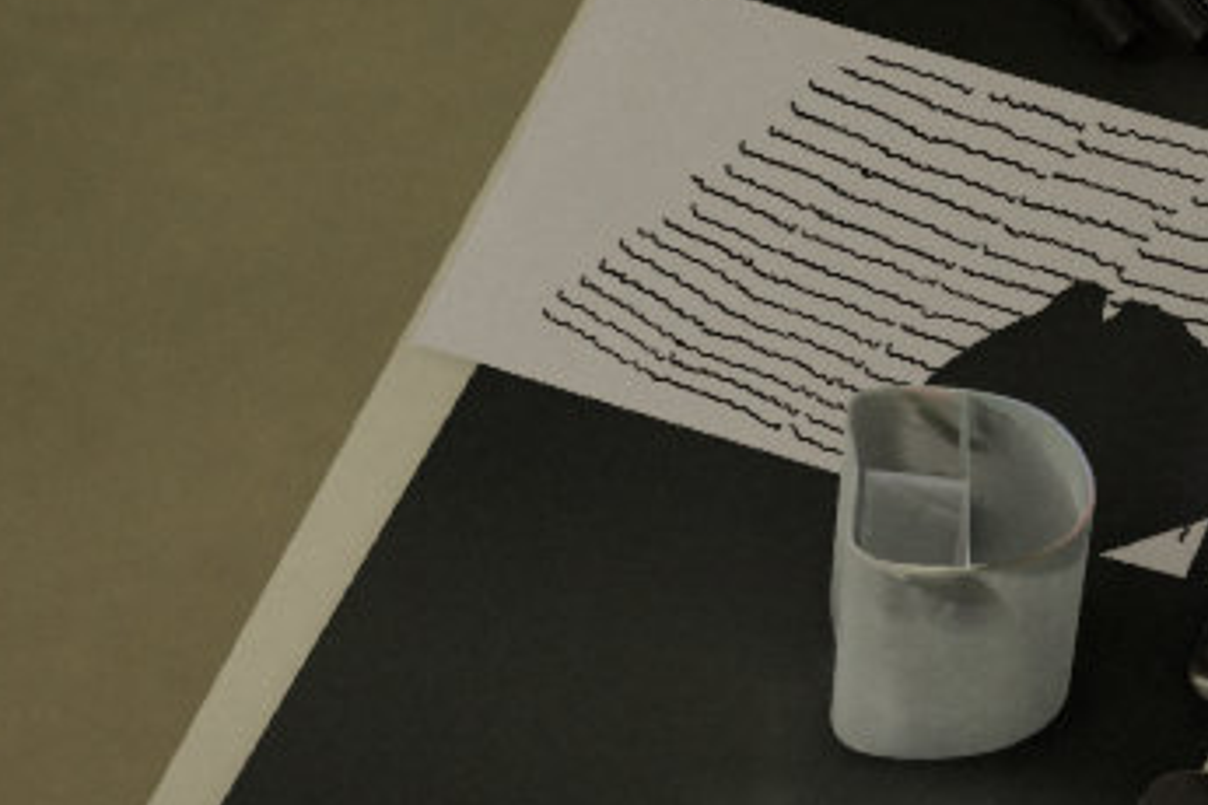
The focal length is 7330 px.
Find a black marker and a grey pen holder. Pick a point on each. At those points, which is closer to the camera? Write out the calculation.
Black marker: pixel (1090, 5), depth ≈ 277.8 cm
Grey pen holder: pixel (929, 638), depth ≈ 250.0 cm
Compare the depths: 250.0 < 277.8
Closer: grey pen holder
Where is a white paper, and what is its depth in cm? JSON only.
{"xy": [768, 218], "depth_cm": 271.7}
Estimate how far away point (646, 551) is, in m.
2.610
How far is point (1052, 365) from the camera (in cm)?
267.6
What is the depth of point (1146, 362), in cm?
267.9
